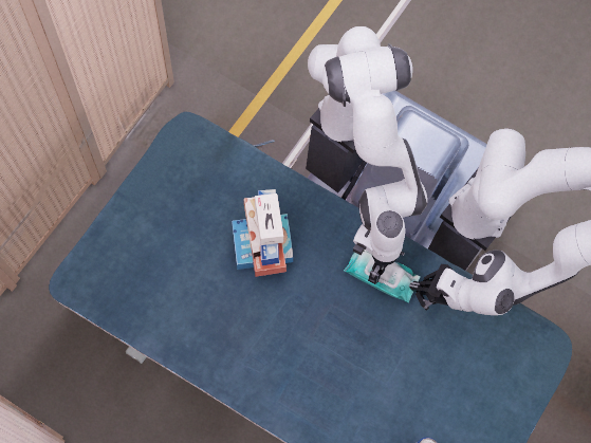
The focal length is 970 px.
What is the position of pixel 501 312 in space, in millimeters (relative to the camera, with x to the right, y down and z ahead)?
(543, 239, 2540)

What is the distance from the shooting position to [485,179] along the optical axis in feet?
8.368

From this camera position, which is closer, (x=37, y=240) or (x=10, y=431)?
(x=10, y=431)

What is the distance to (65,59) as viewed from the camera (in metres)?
2.925

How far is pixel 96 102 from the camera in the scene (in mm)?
3311

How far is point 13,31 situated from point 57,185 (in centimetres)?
90.4

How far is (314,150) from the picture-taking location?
10.295 feet

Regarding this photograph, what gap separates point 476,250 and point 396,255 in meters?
0.397

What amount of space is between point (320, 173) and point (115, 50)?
792 millimetres

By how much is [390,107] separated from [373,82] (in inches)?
2.79

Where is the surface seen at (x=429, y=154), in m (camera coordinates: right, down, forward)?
(0.410, -0.204, 2.955)

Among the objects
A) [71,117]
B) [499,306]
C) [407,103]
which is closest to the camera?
[499,306]

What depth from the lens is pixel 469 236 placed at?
2.870 metres

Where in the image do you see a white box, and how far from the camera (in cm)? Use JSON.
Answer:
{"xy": [266, 205], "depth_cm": 268.1}

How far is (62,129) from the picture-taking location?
10.458ft

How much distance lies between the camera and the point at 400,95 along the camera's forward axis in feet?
11.351

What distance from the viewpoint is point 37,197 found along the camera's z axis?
10.832 ft

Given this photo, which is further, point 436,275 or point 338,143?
point 338,143
